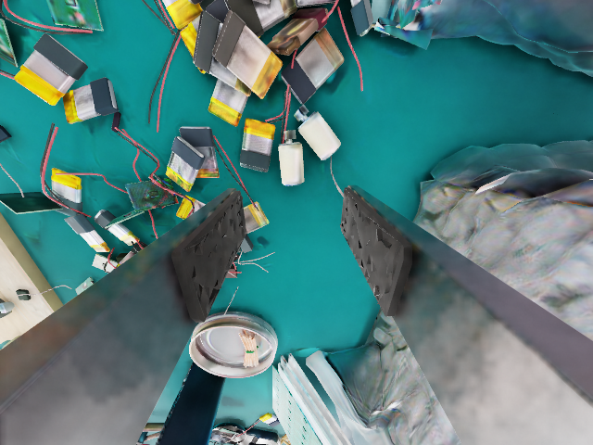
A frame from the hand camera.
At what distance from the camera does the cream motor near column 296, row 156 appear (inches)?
4.6
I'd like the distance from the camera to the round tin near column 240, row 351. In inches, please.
8.5
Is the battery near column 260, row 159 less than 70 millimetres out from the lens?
No.
